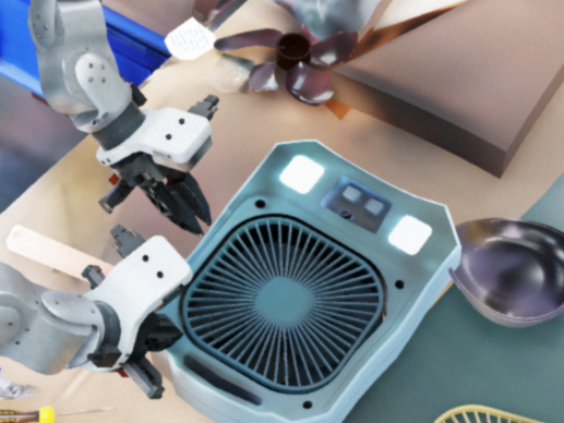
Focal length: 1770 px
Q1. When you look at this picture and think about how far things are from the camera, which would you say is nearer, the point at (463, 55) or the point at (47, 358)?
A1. the point at (47, 358)

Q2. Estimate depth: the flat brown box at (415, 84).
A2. approximately 172 centimetres

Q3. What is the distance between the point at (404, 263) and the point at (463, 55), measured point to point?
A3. approximately 26 centimetres

